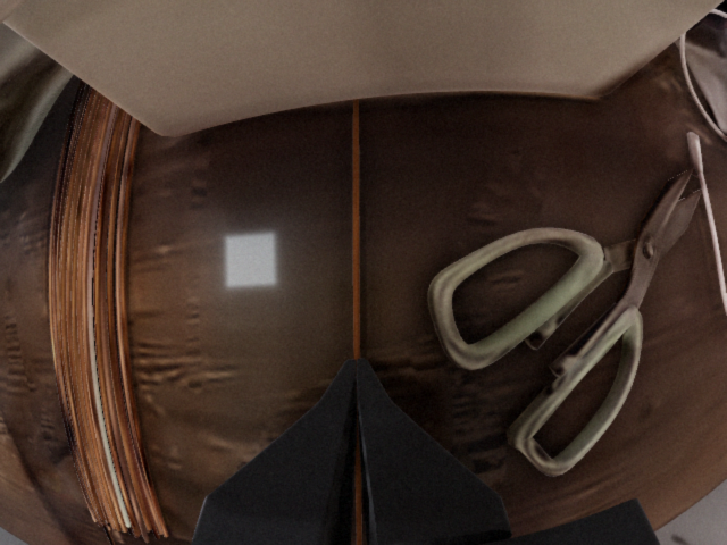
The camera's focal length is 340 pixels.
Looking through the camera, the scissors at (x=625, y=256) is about 122 mm away.
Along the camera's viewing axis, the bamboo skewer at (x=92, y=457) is 106 mm out.
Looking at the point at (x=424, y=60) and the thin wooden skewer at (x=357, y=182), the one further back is the thin wooden skewer at (x=357, y=182).
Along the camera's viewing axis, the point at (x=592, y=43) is 77 mm out.
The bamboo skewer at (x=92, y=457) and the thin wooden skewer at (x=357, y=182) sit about 169 mm from each other.
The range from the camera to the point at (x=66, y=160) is 129 mm.
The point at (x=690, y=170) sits 125 mm from the camera.
